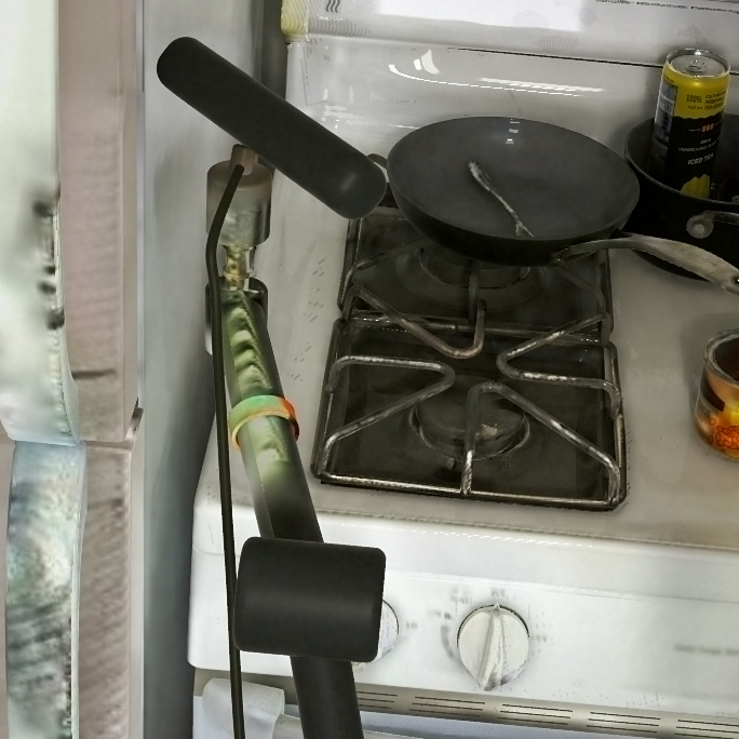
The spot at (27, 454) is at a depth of 1.13m.
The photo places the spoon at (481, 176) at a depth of 1.59m.
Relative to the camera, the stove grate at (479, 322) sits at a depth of 1.43m.
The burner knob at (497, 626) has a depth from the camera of 1.26m.
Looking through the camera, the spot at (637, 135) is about 1.62m away.
